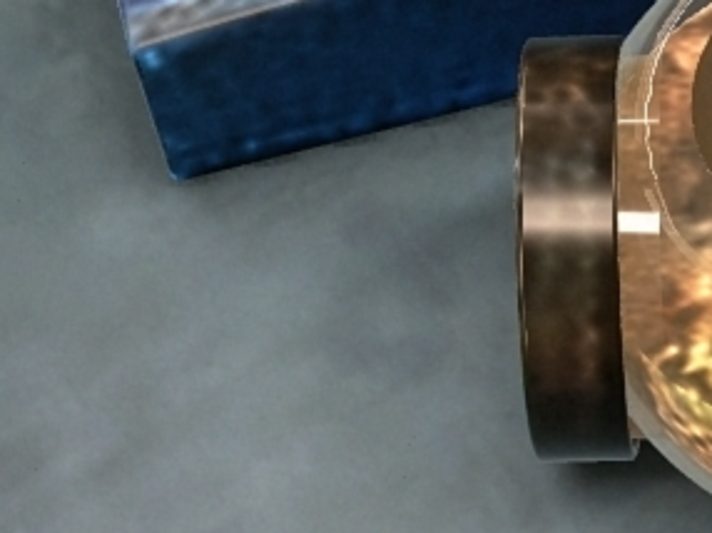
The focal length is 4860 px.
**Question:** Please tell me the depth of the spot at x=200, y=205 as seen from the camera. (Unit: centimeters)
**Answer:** 80.2 cm

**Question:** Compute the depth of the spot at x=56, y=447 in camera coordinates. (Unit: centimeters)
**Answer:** 78.1 cm

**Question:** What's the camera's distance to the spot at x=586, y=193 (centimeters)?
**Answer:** 71.6 cm

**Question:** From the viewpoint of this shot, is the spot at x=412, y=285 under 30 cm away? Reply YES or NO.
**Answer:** NO

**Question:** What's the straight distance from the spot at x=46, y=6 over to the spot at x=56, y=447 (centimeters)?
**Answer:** 8.8 cm

